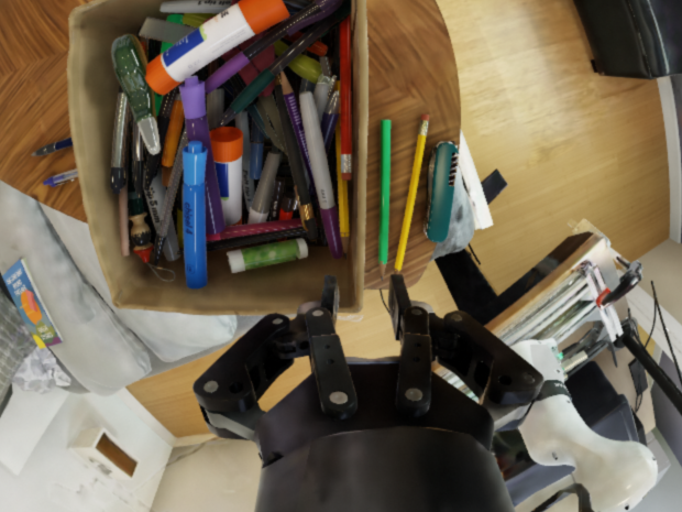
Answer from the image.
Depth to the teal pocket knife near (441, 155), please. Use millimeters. 270
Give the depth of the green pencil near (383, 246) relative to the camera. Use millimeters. 318
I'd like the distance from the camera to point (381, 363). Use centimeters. 13.0
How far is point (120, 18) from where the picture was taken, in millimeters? 177
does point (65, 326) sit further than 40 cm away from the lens yep
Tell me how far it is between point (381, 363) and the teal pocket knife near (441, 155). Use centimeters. 20.1
